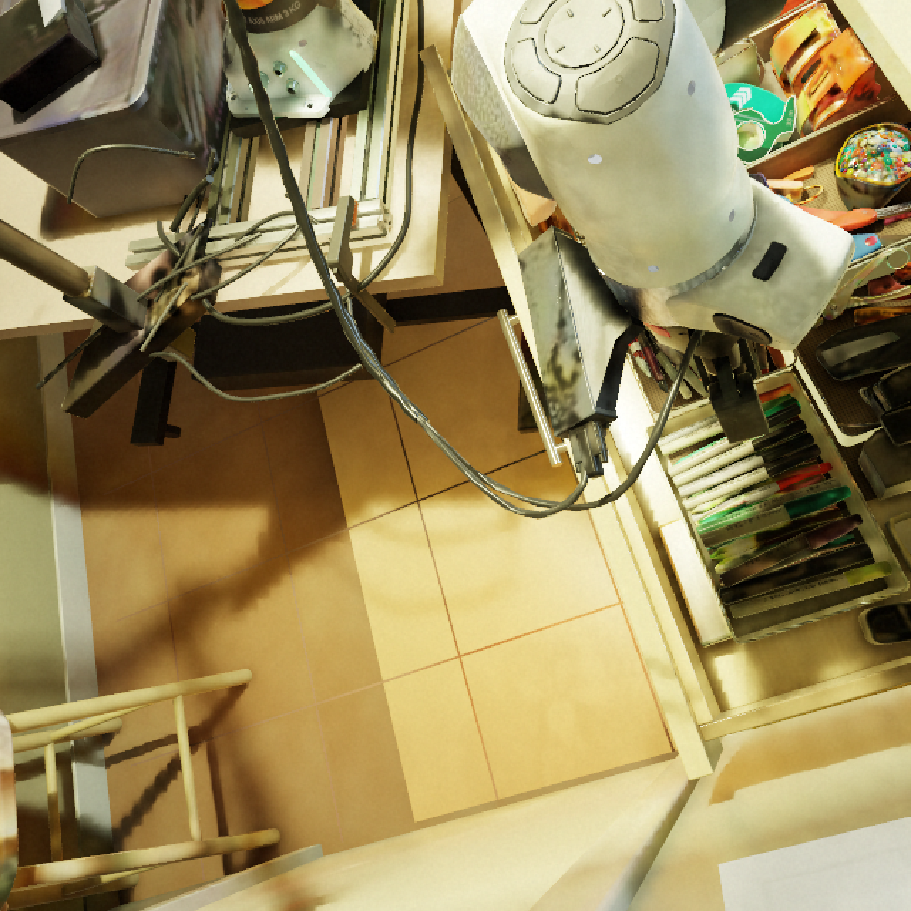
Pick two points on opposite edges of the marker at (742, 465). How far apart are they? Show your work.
Actual span ≈ 13.5 cm
Edge pixels: (679, 493), (812, 436)
Span in pixels = √((812 - 679)² + (493 - 436)²) = 145 px
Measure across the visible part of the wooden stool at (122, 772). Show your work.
Actual span ≈ 30.9 cm
Edge pixels: (108, 694), (140, 872)
Span in pixels = √((140 - 108)² + (872 - 694)²) = 181 px
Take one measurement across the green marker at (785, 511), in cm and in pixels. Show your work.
Actual span ≈ 13.7 cm
Edge pixels: (701, 539), (849, 490)
Span in pixels = √((849 - 701)² + (539 - 490)²) = 156 px
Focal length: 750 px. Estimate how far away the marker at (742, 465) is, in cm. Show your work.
Distance = focal length × actual span / span in pixels = 750 × 13.5 / 145 = 69.8 cm
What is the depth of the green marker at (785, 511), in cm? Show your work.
Distance = focal length × actual span / span in pixels = 750 × 13.7 / 156 = 65.9 cm
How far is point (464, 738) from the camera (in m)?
1.524
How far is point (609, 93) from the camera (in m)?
0.285
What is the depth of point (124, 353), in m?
0.996
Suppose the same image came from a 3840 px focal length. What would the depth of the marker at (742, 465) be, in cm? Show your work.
Distance = focal length × actual span / span in pixels = 3840 × 13.5 / 145 = 357.5 cm
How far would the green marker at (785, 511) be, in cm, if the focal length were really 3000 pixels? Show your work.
Distance = focal length × actual span / span in pixels = 3000 × 13.7 / 156 = 263.5 cm
